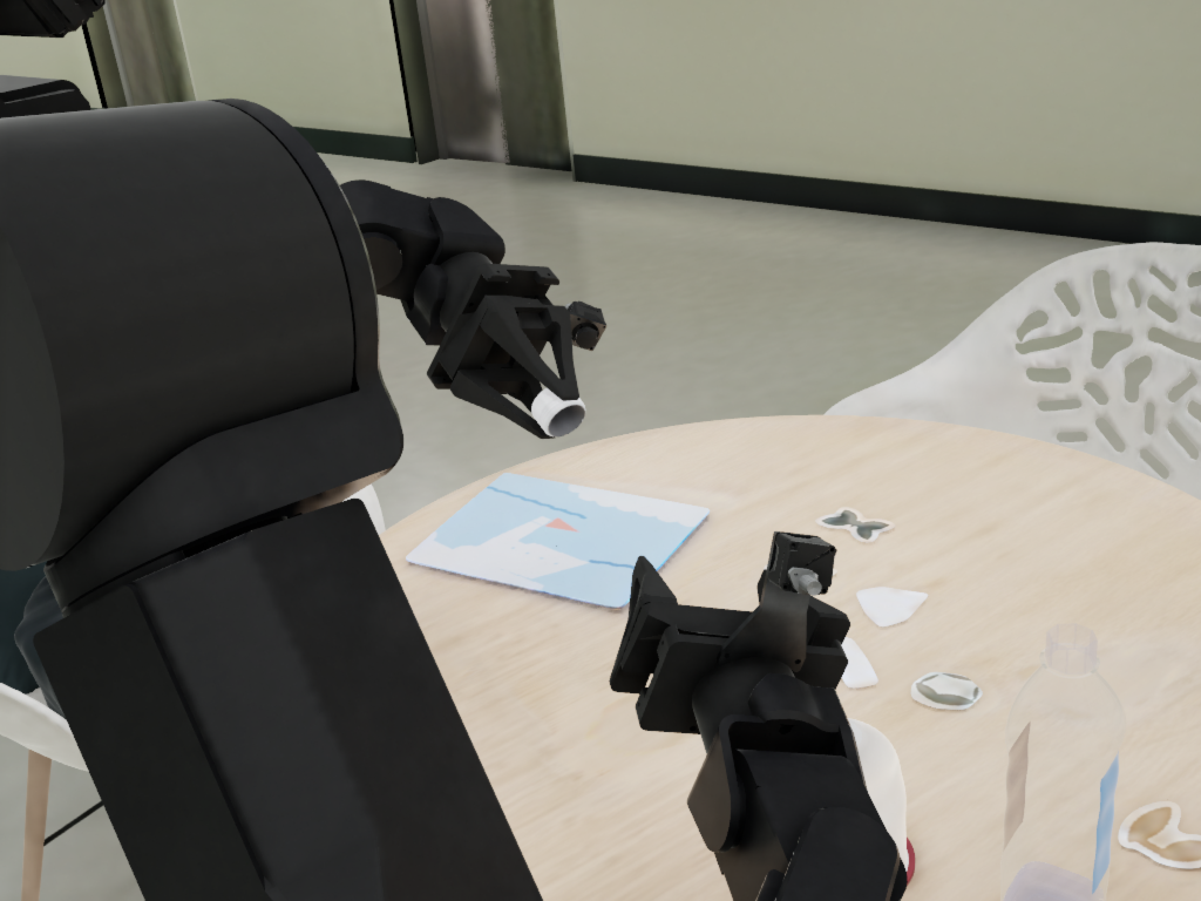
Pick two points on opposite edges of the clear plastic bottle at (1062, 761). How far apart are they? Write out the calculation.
Physical span ≈ 6.4 cm
Endpoints: (1008, 760), (1118, 764)
Span in the image = sqrt((1118 - 1008)^2 + (764 - 760)^2) = 110 px
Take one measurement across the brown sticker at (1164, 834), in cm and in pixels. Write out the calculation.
Physical span ≈ 5.0 cm
Endpoints: (1118, 834), (1197, 834)
Span in the image = 1197 - 1118 = 79 px
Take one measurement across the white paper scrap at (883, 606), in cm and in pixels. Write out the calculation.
Physical span ≈ 5.0 cm
Endpoints: (860, 606), (919, 606)
Span in the image = 919 - 860 = 59 px
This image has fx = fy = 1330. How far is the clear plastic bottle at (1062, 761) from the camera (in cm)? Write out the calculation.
Depth = focal length * physical span / span in the image = 1330 * 6.4 / 110 = 77.4 cm
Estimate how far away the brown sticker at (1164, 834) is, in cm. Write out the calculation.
Depth = focal length * physical span / span in the image = 1330 * 5.0 / 79 = 84.2 cm
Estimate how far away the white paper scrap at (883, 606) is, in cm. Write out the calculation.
Depth = focal length * physical span / span in the image = 1330 * 5.0 / 59 = 112.7 cm
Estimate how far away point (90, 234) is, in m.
0.327
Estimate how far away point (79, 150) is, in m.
0.341
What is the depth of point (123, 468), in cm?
34.0
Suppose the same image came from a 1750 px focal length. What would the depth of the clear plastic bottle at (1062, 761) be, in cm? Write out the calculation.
Depth = focal length * physical span / span in the image = 1750 * 6.4 / 110 = 101.8 cm
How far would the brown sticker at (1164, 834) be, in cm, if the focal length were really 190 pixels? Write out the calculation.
Depth = focal length * physical span / span in the image = 190 * 5.0 / 79 = 12.0 cm
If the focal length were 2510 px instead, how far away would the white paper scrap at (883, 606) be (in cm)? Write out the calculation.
Depth = focal length * physical span / span in the image = 2510 * 5.0 / 59 = 212.7 cm
